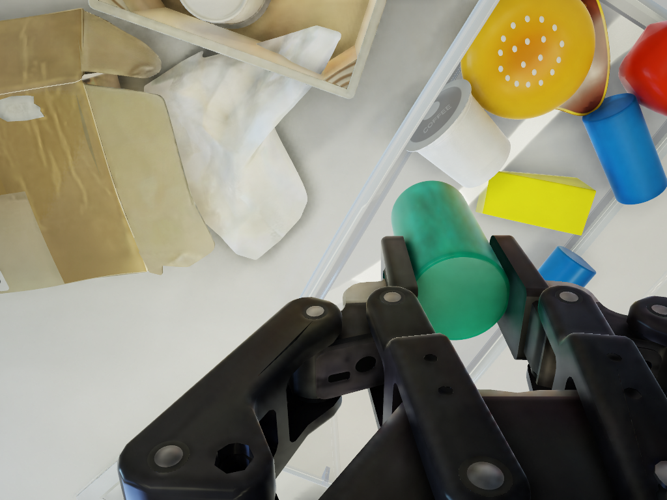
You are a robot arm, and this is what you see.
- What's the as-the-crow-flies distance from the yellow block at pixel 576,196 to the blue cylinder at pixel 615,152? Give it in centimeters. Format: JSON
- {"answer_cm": 3.3}
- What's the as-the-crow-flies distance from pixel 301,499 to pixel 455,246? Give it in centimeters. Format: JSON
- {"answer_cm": 40.9}
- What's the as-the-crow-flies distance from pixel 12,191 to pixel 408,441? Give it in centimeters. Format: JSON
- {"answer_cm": 29.3}
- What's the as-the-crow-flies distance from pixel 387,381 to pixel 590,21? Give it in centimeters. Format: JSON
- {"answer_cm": 25.9}
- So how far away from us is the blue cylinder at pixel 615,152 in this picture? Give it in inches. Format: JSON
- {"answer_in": 12.1}
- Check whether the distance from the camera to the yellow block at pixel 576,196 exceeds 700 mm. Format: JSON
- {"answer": false}
